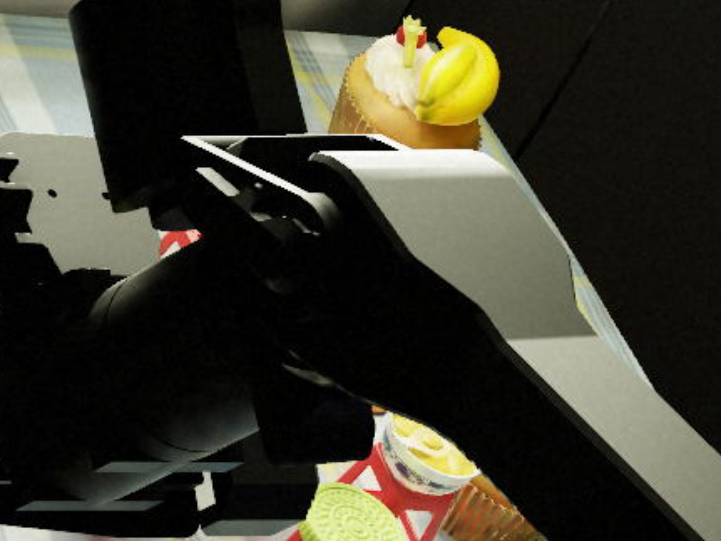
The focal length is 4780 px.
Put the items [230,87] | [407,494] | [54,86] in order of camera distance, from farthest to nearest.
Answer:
1. [54,86]
2. [407,494]
3. [230,87]

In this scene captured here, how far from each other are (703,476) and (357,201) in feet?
0.41

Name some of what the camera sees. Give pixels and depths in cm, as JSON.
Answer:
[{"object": "light green disc", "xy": [375, 538], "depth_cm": 177.6}]

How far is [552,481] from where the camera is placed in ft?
4.10

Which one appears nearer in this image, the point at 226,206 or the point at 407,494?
the point at 226,206

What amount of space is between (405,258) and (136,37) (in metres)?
0.13

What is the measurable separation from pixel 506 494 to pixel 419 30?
749 mm

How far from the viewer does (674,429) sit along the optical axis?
1258 mm

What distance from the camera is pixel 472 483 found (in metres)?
1.85

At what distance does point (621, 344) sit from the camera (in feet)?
6.67

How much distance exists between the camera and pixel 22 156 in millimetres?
1432

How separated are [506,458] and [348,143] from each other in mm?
134

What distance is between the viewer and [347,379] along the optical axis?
1.29 m

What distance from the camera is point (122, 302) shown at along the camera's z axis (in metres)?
1.37

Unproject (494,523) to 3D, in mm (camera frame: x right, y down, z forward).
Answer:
(52, 98, 1863)

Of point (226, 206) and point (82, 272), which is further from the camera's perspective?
point (82, 272)

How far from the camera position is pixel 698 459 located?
1.25 m

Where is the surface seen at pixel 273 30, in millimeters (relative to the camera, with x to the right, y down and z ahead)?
(-25, -68, 1365)
